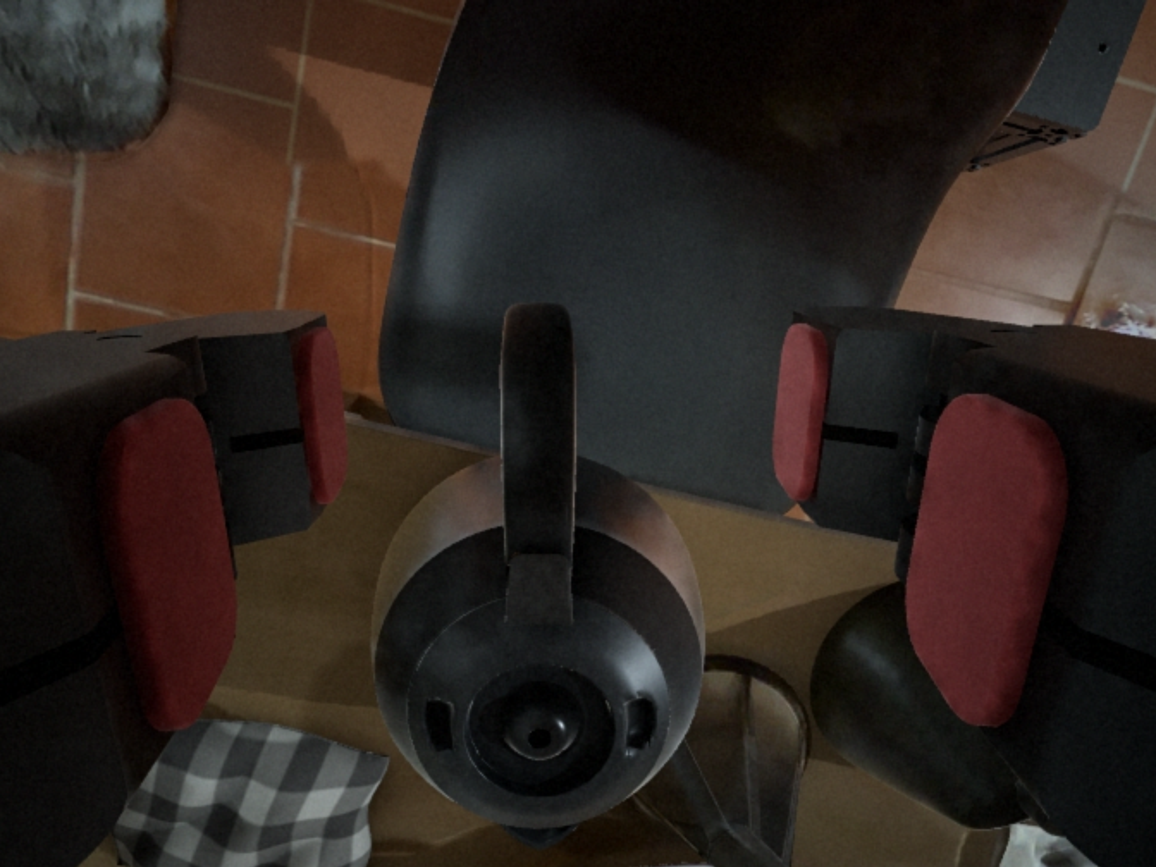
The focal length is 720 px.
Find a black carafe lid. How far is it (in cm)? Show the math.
Pixel: (506, 721)
Endpoints: (449, 797), (625, 621)
Size in the image = √((625 − 449)² + (797 − 621)²) = 249 px
Real size ≈ 8.6 cm
Distance from the camera = focal length × real size ÷ size in the image = 720 × 8.6 ÷ 249 = 24.9 cm
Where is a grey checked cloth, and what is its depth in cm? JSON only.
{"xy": [231, 788], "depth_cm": 35.7}
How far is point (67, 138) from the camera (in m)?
0.93
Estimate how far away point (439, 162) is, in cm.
53.5
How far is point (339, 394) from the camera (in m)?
0.16
